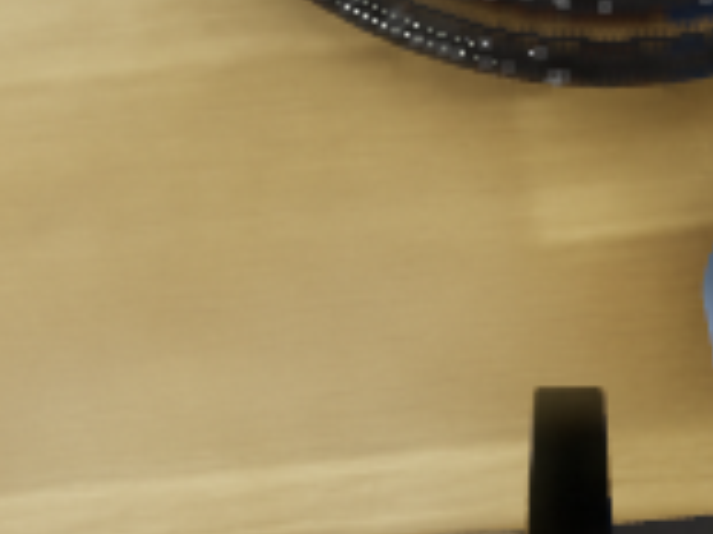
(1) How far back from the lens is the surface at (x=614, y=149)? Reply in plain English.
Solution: The surface at (x=614, y=149) is at a depth of 20.1 cm.
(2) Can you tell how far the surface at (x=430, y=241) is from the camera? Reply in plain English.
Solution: The camera sees the surface at (x=430, y=241) at a depth of 20.8 cm.
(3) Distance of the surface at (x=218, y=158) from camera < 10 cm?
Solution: no
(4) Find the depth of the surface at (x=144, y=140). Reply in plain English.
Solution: Relative to the camera, the surface at (x=144, y=140) sits at a depth of 20.8 cm.
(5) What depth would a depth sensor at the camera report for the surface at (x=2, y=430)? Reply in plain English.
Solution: The depth of the surface at (x=2, y=430) is 22.4 cm.
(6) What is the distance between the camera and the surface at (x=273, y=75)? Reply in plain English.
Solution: From the viewpoint of this photo, the surface at (x=273, y=75) is 20.4 cm away.
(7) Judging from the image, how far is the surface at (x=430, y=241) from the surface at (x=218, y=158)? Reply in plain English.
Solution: The surface at (x=218, y=158) lies at a distance from the surface at (x=430, y=241) of about 2.8 cm.
